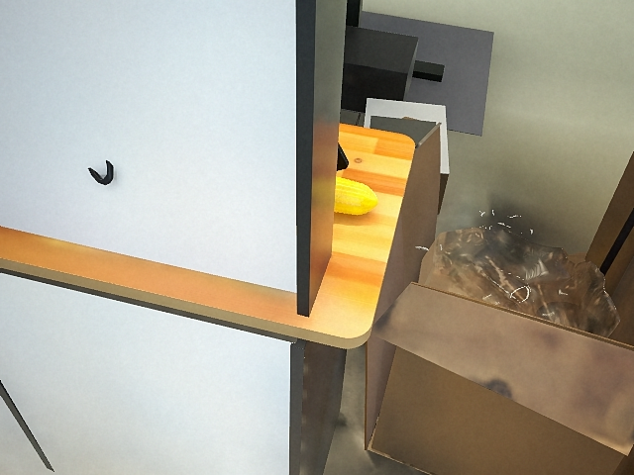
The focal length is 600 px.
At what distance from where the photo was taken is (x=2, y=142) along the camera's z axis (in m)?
0.456

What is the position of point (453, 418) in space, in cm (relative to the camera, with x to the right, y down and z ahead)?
(20.1, 26.7, 89.3)

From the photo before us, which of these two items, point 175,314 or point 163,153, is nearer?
point 163,153

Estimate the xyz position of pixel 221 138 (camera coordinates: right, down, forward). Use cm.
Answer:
(-6.3, -6.5, 39.6)

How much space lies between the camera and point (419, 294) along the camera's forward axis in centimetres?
79.5

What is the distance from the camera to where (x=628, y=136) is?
170.7 cm

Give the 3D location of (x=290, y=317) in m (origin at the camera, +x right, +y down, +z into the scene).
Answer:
(-0.021, 0.062, 0.473)

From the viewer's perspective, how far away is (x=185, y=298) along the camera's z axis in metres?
0.483

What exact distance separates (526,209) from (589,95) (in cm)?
63.4

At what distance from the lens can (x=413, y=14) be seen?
220.4 cm

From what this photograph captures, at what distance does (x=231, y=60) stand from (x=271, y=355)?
0.244 metres

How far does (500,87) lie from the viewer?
6.111ft

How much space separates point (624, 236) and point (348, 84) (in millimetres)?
894

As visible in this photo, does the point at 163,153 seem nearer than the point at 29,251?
Yes

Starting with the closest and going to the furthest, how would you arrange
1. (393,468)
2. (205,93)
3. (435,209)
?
1. (205,93)
2. (393,468)
3. (435,209)

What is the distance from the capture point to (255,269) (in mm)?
483

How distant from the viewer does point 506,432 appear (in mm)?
870

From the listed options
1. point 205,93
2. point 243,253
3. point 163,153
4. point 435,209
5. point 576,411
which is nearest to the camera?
point 205,93

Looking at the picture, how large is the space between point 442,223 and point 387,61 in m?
0.508

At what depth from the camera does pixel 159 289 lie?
488mm

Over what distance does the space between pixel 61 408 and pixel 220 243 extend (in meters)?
0.343

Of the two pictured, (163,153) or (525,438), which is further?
(525,438)

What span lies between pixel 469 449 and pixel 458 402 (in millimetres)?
97
